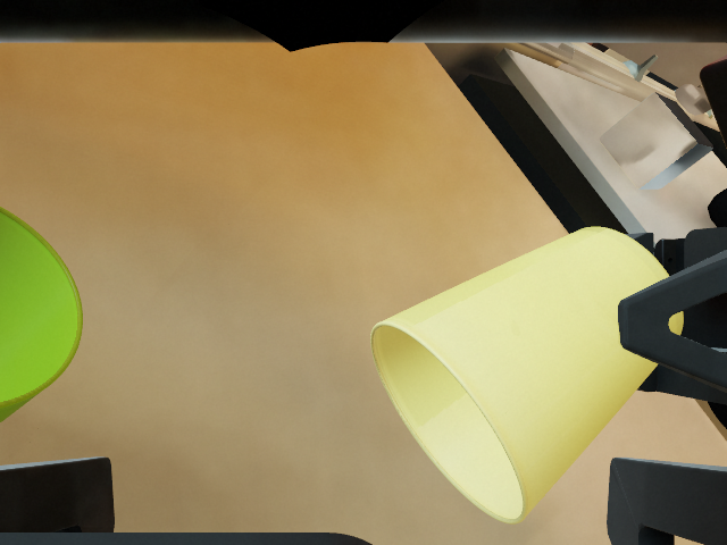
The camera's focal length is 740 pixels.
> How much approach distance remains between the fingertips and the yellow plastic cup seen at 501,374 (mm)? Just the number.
77
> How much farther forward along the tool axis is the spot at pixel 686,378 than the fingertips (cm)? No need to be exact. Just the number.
16
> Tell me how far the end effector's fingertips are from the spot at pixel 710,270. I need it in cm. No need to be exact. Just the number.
15
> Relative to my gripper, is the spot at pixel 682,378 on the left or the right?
right
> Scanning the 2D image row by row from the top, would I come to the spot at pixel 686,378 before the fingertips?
yes
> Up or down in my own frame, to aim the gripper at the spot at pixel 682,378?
down
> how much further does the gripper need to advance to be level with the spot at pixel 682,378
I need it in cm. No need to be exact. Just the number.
17
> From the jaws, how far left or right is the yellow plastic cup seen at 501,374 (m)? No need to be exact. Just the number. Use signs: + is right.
+0.04
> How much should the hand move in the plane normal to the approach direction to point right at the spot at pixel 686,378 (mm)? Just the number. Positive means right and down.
[+132, +32]
